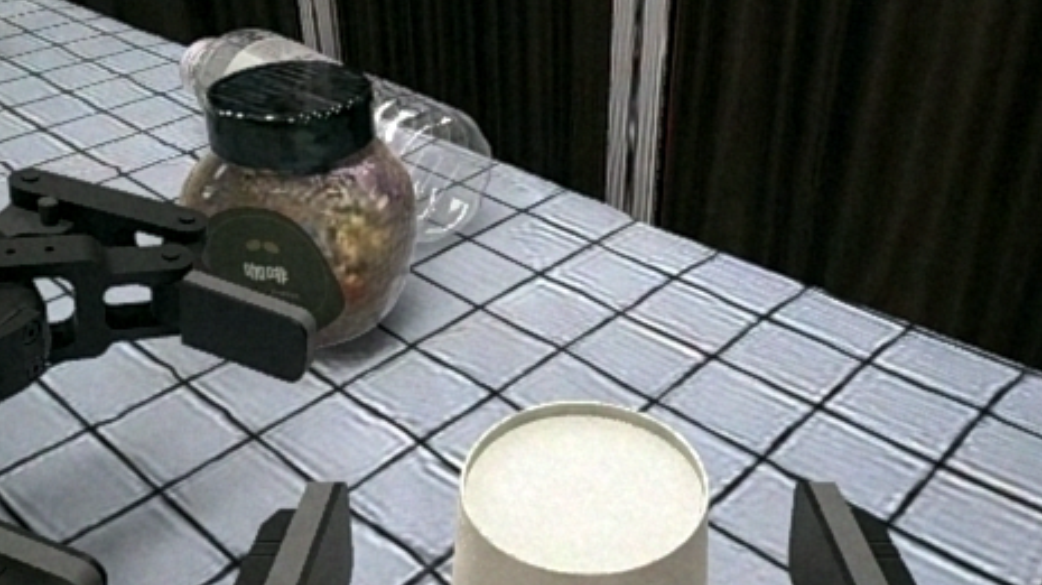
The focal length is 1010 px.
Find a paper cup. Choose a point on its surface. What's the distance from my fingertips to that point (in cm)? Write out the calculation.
Where the fingertips would meet: at (569, 505), depth: about 20.0 cm
Paper cup: at (563, 530), depth: about 20.5 cm
Ahead = object depth - fingertip depth = 20.5 - 20.0 = 0.5 cm
Right of the fingertips: about -0.1 cm
Down from the fingertips: about 0.6 cm
Total distance = sqrt(ahead^2 + right^2 + down^2) = sqrt(0.5^2 + (-0.1)^2 + 0.6^2) = 0.8 cm
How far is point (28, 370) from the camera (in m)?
0.26
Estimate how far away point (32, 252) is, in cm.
26.0
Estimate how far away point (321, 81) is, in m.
0.38
